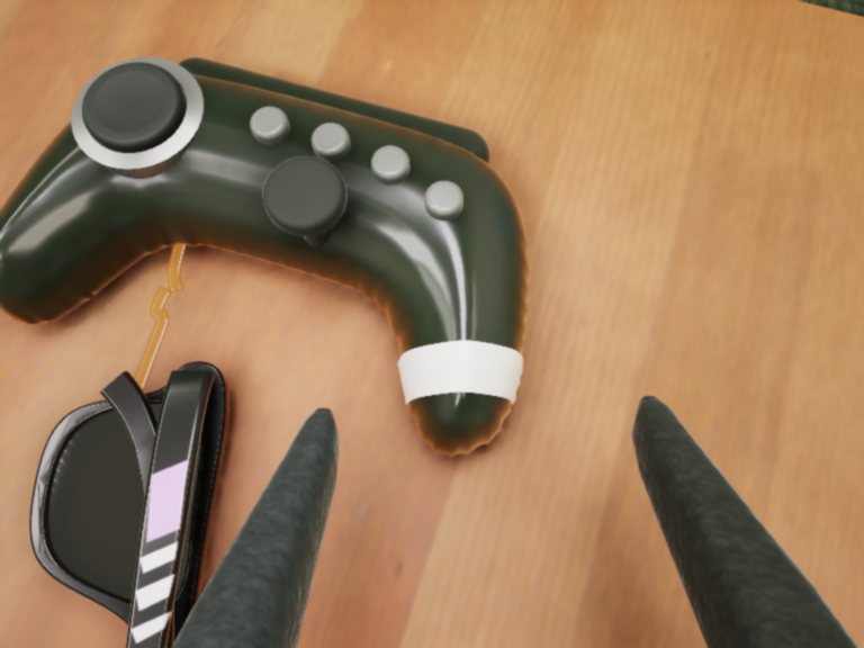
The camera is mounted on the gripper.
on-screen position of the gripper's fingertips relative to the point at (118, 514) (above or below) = Above.
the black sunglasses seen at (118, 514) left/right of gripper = Left.
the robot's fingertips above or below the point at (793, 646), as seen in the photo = Above.
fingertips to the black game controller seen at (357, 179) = 0.077 m.
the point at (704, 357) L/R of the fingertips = Right.
